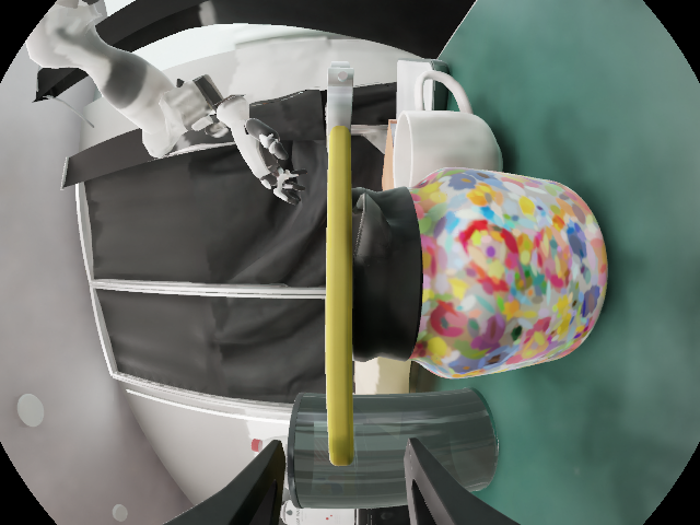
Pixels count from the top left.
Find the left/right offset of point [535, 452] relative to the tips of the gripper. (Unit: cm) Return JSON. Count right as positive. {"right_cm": 13.5}
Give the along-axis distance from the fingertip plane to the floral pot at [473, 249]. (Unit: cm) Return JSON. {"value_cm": 2.7}
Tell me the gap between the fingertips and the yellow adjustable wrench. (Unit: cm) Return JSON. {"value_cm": 5.8}
